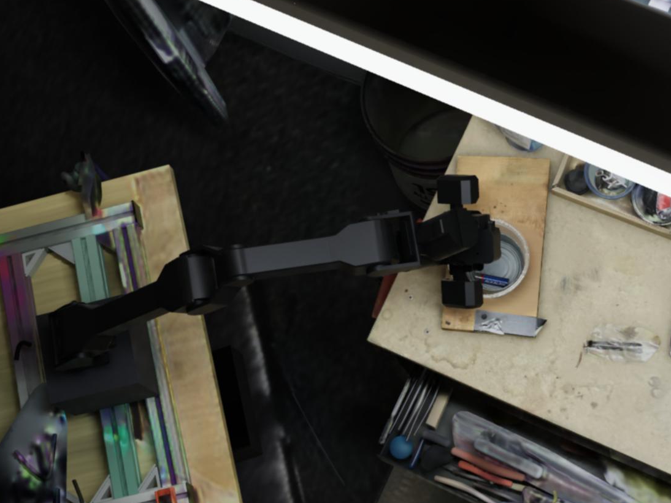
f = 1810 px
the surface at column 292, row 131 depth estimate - 373 cm
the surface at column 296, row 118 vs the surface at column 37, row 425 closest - The surface at column 37, row 425
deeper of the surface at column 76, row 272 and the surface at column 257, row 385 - The surface at column 257, row 385
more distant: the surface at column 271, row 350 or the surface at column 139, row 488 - The surface at column 271, row 350
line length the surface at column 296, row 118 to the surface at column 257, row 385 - 56 cm
